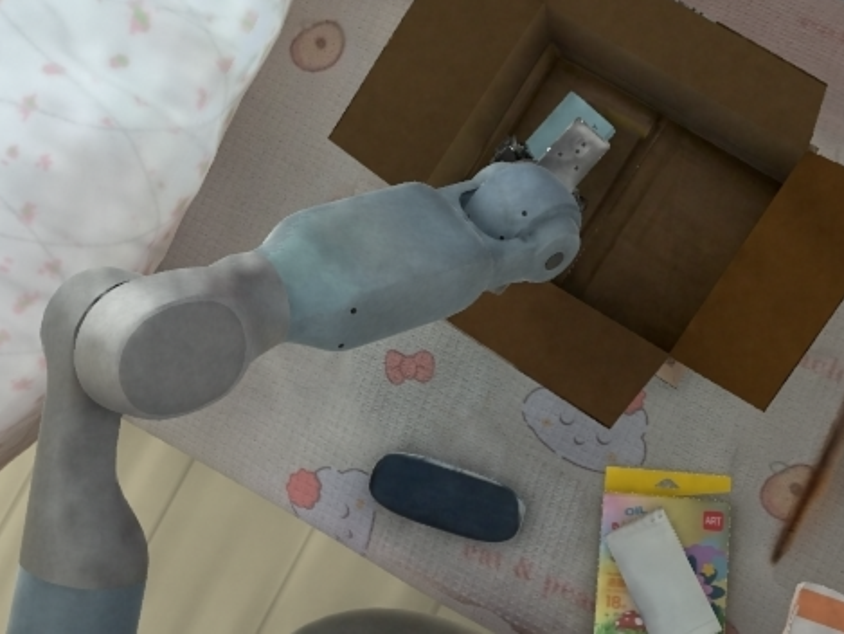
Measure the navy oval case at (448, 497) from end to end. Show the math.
True size: about 16.3 cm
Endpoints: (370, 473), (521, 520)
Size in the image = sqrt((521 - 370)^2 + (520 - 473)^2) = 158 px
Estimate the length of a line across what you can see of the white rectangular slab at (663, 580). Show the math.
True size: about 6.7 cm
Endpoints: (631, 597), (692, 567)
Size in the image = sqrt((692 - 631)^2 + (597 - 567)^2) = 68 px
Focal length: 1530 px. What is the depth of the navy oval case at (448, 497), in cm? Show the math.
Distance = focal length * true size / size in the image = 1530 * 16.3 / 158 = 157.8 cm
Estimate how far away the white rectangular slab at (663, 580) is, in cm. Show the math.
Distance = focal length * true size / size in the image = 1530 * 6.7 / 68 = 150.8 cm
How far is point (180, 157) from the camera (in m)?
1.37
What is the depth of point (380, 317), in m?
1.13
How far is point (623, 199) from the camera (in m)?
1.61
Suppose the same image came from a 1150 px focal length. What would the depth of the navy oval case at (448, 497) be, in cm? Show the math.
Distance = focal length * true size / size in the image = 1150 * 16.3 / 158 = 118.6 cm
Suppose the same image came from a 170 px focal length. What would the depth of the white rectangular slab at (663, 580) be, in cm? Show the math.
Distance = focal length * true size / size in the image = 170 * 6.7 / 68 = 16.8 cm
